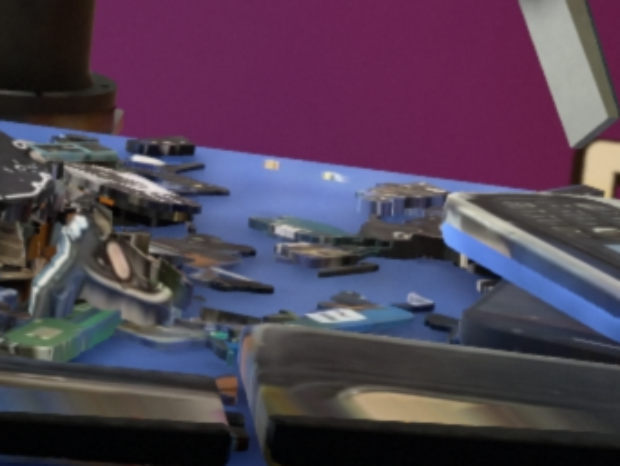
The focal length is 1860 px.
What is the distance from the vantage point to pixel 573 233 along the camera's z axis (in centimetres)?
50.8

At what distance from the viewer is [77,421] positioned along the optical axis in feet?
1.15

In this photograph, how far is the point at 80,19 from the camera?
103.0 centimetres

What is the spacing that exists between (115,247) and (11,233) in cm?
4.0

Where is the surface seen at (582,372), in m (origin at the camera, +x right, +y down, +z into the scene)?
(0.061, 0.031, 0.417)

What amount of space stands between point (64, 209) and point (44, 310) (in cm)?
9.2

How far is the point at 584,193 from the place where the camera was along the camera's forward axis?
2.180 ft

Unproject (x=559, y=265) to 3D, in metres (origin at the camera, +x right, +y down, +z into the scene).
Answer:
(0.063, 0.008, 0.475)

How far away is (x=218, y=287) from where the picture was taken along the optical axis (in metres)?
0.49

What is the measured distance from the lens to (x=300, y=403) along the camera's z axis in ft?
1.22

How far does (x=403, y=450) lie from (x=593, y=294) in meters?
0.11

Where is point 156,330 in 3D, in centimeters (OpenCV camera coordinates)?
(-3.6, 2.3, 44.1)

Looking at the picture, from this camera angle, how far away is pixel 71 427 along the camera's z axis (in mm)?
349

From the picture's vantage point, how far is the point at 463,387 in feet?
1.30

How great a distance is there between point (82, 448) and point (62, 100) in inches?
26.63

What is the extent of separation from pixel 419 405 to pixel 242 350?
0.166ft

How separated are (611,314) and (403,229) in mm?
128

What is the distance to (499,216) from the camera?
1.696 ft
